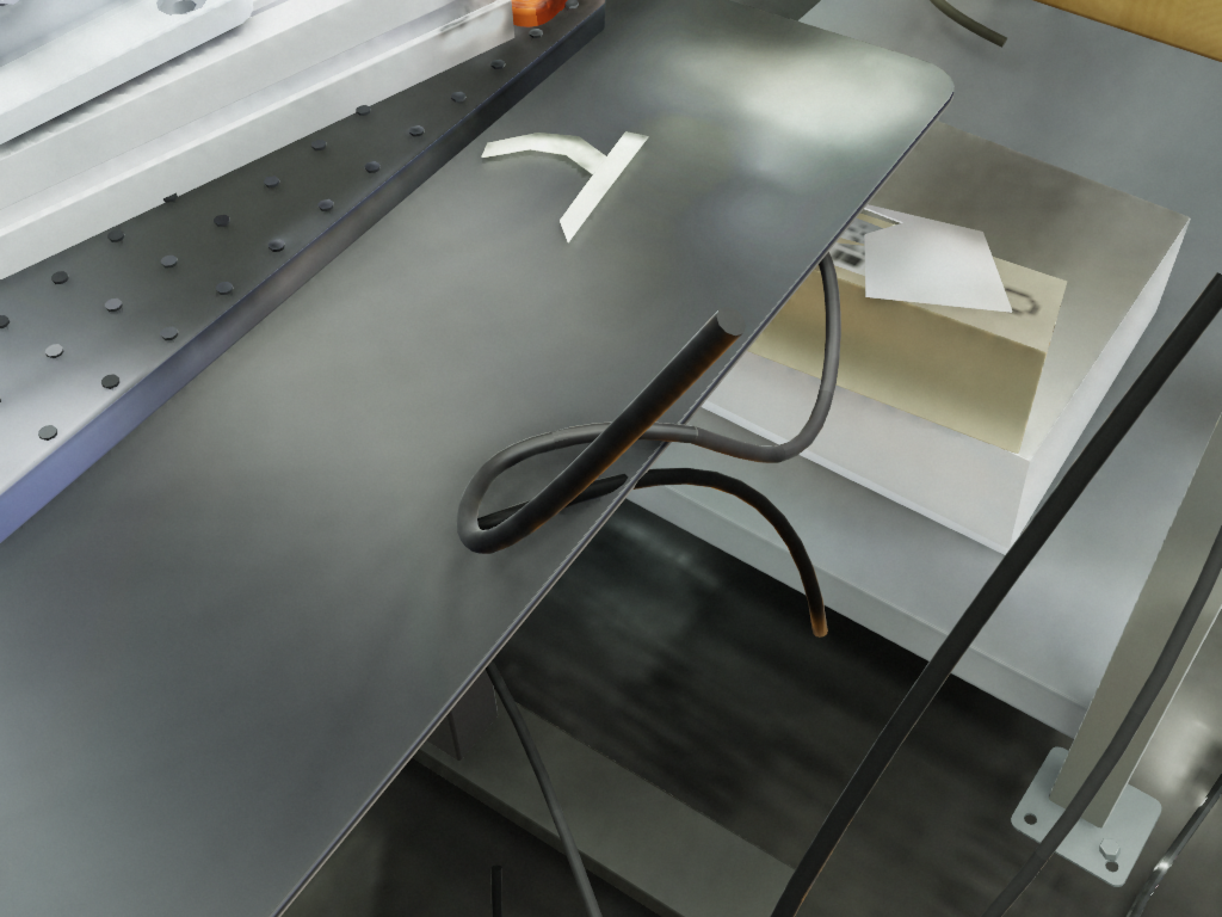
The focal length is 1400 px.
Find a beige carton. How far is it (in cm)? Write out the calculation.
Location: (917, 346)
Edge pixels: (907, 412), (959, 226)
Apparent size = √((959 - 907)² + (412 - 226)²) = 193 px
True size ≈ 14.8 cm
Distance = focal length · true size / apparent size = 1400 · 14.8 / 193 = 107.4 cm
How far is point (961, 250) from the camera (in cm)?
105.8
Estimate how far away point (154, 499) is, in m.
0.42
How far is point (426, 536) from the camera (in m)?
0.40
